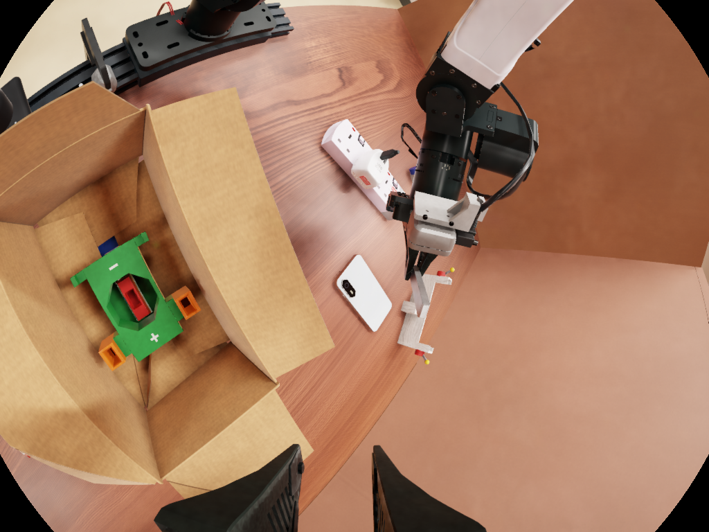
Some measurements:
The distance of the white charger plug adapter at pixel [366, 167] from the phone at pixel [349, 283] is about 188 millimeters.
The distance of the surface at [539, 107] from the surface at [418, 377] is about 719 millimeters.
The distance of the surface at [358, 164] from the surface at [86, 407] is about 434 millimeters.
